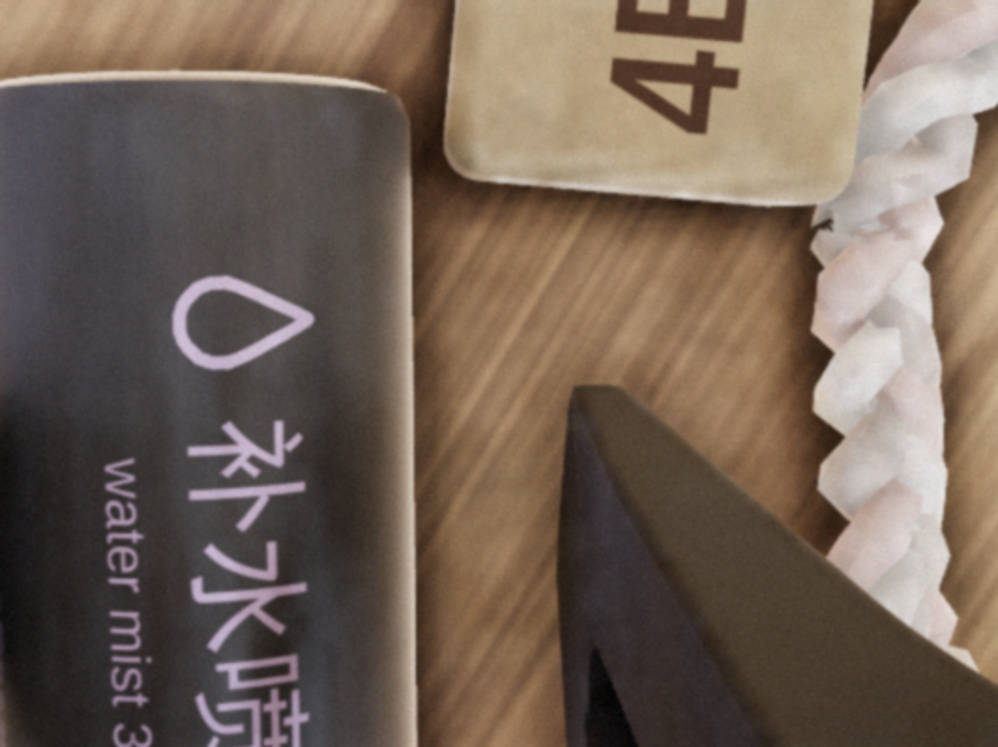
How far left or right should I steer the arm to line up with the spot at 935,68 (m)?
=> right by 0.042
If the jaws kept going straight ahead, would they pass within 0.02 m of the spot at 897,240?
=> No
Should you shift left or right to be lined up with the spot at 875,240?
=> right
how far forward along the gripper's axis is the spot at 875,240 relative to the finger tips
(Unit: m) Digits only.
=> 0.015
